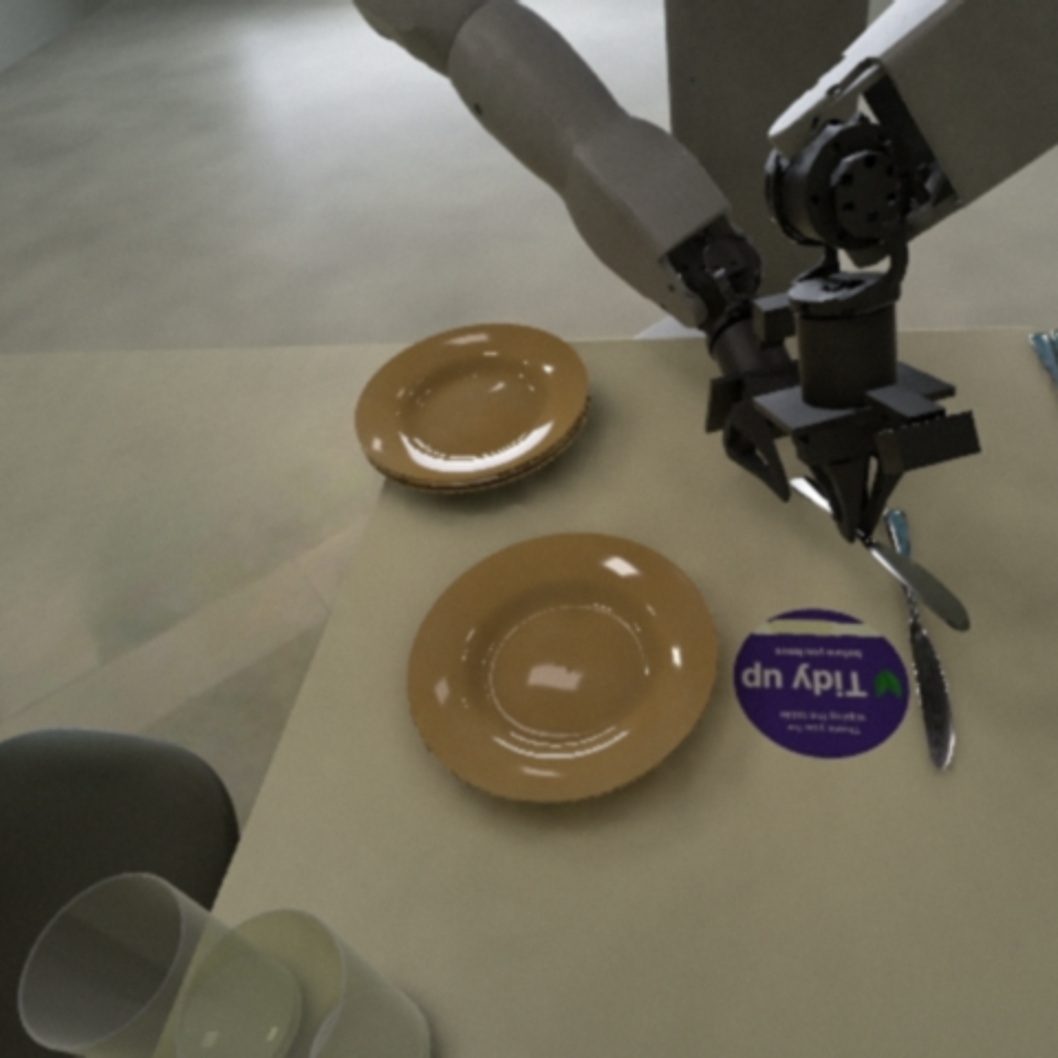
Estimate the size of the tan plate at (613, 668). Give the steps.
True size ~ 22.2 cm
Edge pixels: (408, 667), (718, 667)
Size in pixels = 718 - 408 = 310 px
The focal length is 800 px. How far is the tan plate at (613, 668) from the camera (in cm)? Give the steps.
Distance = focal length * true size / size in pixels = 800 * 22.2 / 310 = 57.3 cm
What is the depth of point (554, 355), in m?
0.80
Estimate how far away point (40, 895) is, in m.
0.78
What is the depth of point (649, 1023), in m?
0.44
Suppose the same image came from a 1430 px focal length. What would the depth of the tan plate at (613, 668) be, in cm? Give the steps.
Distance = focal length * true size / size in pixels = 1430 * 22.2 / 310 = 102.4 cm
